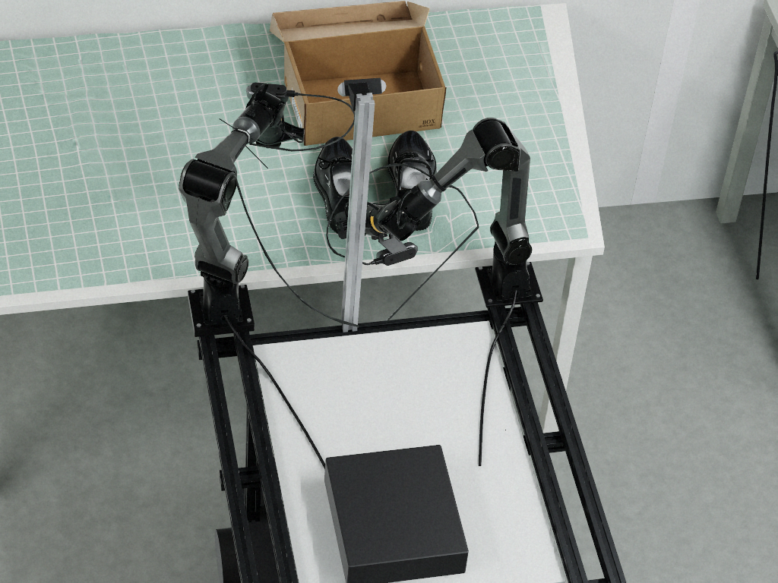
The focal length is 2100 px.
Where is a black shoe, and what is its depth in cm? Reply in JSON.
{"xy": [409, 149], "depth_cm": 459.2}
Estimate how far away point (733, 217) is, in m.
5.640
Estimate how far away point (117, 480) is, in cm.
495.8
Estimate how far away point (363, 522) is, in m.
3.977
